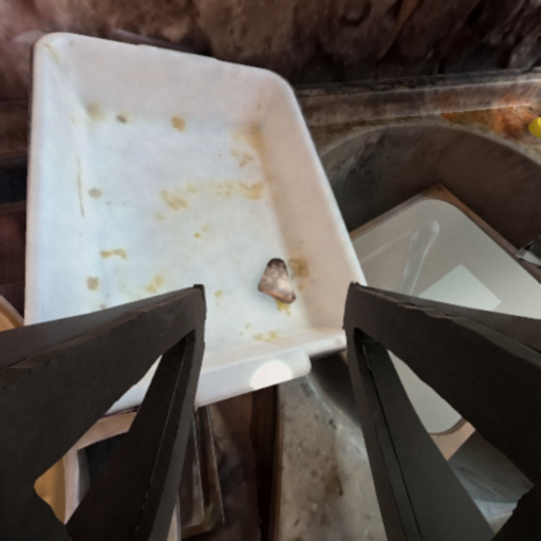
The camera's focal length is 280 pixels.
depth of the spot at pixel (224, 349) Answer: 23.2 cm
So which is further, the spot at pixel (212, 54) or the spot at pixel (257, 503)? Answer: the spot at pixel (212, 54)
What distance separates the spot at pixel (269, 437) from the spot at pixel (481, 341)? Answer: 26.8 cm
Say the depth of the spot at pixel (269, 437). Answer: 25.5 cm
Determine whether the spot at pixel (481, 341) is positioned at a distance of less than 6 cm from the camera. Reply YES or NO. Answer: YES
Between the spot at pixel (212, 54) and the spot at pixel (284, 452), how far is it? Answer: 40.2 cm
